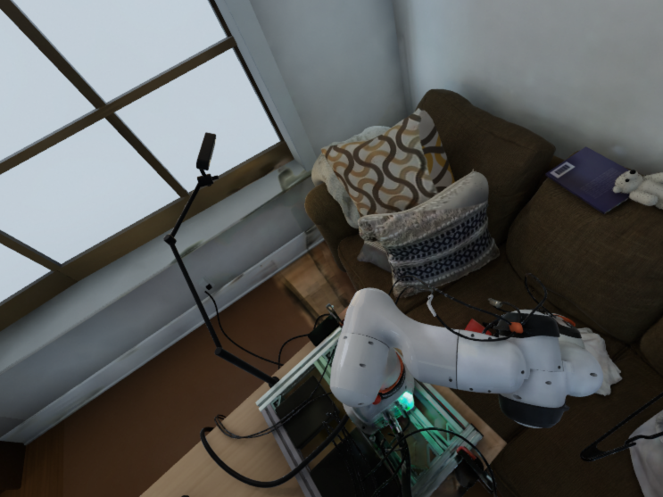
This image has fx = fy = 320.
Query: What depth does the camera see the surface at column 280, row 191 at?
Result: Its depth is about 1.93 meters.
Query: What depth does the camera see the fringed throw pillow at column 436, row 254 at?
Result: Its depth is about 1.24 meters.
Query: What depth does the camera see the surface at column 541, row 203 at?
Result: Its depth is about 1.16 meters.
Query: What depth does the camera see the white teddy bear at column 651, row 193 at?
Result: Its depth is about 0.93 meters.
